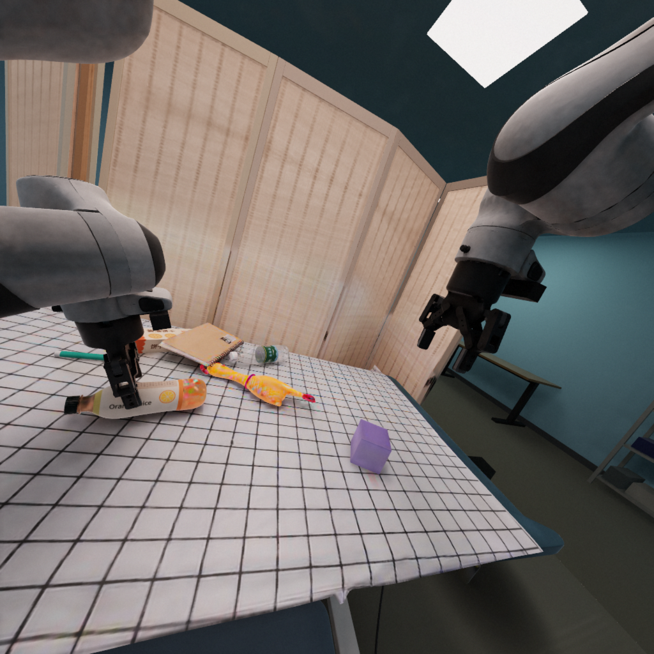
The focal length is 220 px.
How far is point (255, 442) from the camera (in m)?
0.466
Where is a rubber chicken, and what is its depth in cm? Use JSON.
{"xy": [279, 389], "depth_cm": 58.2}
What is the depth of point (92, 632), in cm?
21.0
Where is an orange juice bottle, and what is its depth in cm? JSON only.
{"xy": [175, 398], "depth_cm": 44.4}
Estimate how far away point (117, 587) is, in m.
0.236
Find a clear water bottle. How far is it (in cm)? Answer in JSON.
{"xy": [250, 357], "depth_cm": 71.9}
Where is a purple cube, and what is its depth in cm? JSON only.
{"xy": [375, 447], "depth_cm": 48.6}
